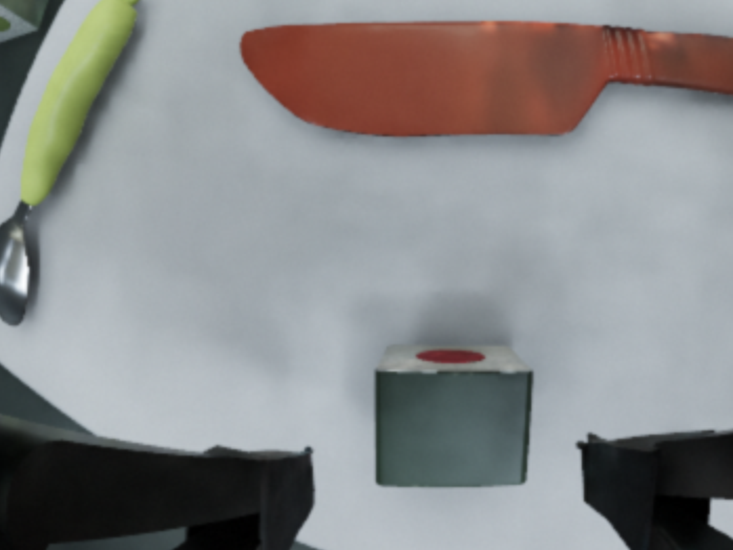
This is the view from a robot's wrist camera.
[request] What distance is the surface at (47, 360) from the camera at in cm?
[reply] 16.1
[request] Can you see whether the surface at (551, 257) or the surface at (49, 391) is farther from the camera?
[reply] surface at (49, 391)
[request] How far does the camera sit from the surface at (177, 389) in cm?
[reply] 15.2
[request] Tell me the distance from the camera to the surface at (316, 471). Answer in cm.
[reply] 14.6
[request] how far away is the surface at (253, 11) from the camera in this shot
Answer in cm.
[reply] 14.7
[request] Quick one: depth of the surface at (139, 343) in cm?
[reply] 15.4
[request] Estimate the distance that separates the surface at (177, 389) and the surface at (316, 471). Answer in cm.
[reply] 5.4
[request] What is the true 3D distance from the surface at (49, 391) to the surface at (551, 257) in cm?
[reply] 19.7
